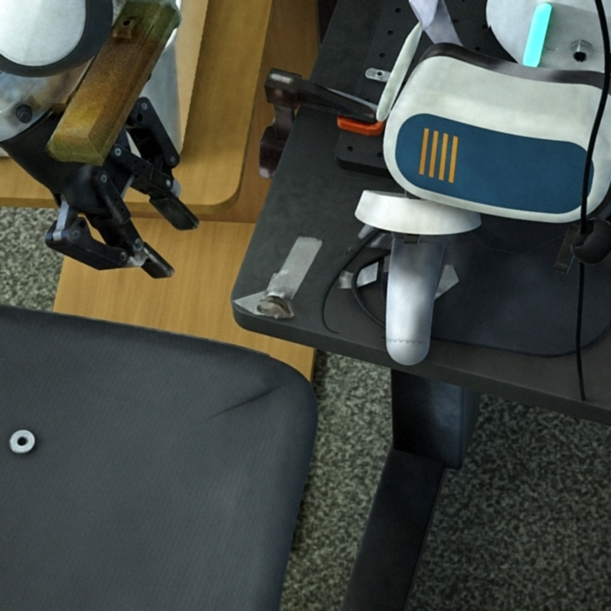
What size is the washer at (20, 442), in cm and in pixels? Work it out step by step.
Actual size ≈ 2.0 cm
Edges: (10, 447), (33, 436)
Size in pixels = sqrt((33 - 10)^2 + (447 - 436)^2) = 25 px
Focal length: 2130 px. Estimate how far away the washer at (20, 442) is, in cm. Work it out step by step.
Distance from the camera = focal length * actual size / size in pixels = 2130 * 2.0 / 25 = 170.4 cm
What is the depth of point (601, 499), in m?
2.40
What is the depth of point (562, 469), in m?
2.42
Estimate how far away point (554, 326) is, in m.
1.64
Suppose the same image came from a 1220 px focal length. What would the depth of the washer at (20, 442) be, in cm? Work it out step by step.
Distance from the camera = focal length * actual size / size in pixels = 1220 * 2.0 / 25 = 97.6 cm
